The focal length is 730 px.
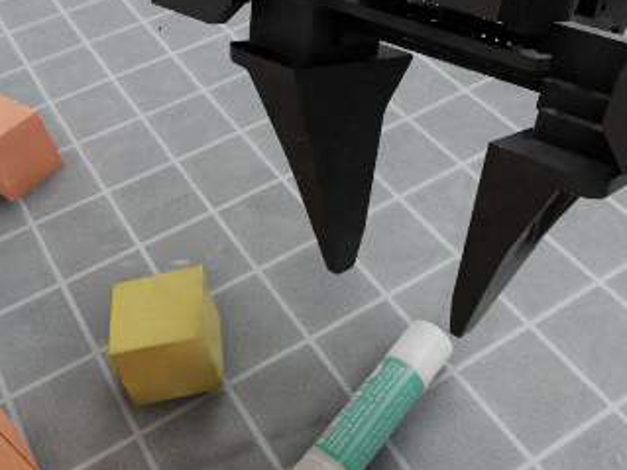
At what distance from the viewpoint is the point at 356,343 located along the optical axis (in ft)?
0.975

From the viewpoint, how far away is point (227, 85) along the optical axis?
0.438m

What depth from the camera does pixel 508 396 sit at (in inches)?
10.58

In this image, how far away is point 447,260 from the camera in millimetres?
321

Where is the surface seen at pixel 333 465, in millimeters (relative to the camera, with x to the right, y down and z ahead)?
(8, 79, 240)

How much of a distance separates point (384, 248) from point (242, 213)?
0.245 feet

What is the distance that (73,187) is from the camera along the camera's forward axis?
15.44 inches

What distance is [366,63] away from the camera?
22.7cm

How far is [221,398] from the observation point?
0.945ft

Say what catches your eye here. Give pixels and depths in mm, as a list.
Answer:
- orange red cube (8, 138): 376 mm

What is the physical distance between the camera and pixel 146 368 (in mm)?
276

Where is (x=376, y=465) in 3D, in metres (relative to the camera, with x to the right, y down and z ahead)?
(0.024, 0.085, 0.257)
